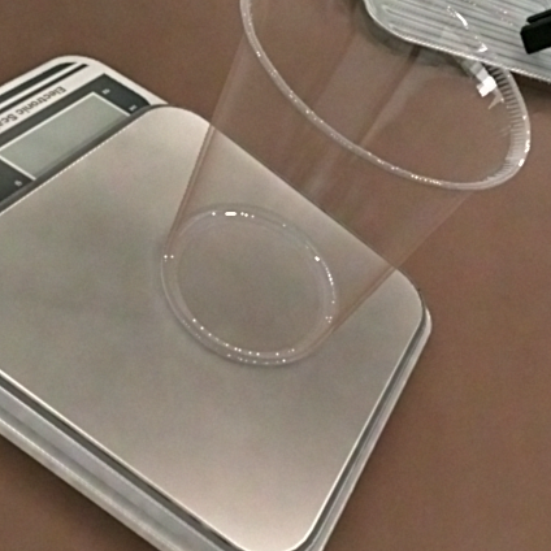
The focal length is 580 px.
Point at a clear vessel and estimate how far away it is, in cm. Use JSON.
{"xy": [351, 44], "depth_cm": 16.0}
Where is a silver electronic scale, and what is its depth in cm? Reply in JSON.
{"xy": [72, 330], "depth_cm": 17.3}
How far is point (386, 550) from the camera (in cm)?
22.4
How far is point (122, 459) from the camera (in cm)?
16.1
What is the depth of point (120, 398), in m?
0.169
